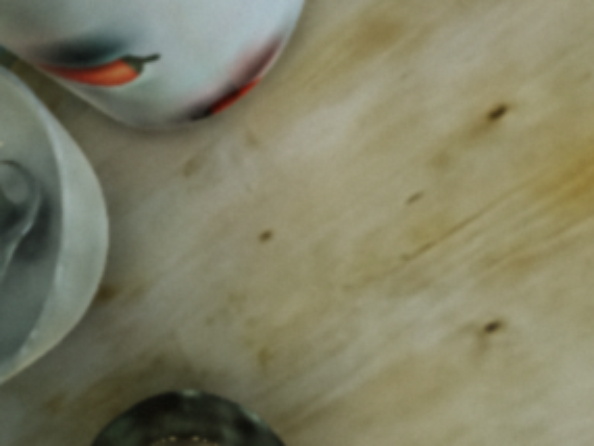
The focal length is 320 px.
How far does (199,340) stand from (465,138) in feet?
0.479

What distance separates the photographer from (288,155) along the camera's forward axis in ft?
0.509

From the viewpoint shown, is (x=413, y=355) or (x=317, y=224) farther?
(x=317, y=224)

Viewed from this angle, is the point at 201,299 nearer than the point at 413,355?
No

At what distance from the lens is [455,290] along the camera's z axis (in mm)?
125

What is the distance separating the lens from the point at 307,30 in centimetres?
16.7

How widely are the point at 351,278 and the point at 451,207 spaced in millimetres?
49

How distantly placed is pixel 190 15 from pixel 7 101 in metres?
0.103

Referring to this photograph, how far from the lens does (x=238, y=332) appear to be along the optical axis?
142 mm

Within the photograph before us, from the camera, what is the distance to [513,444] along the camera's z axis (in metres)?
0.108

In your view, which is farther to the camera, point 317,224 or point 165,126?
point 165,126

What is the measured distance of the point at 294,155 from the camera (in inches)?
6.08

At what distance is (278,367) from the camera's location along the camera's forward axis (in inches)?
5.27

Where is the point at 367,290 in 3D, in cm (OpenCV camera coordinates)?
(2.9, 3.2, 13.3)

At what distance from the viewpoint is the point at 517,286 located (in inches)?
4.76

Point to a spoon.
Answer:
[5, 215]

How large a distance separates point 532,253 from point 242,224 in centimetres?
11.9

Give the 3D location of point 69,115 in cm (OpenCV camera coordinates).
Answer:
(-13.1, -5.5, 19.3)
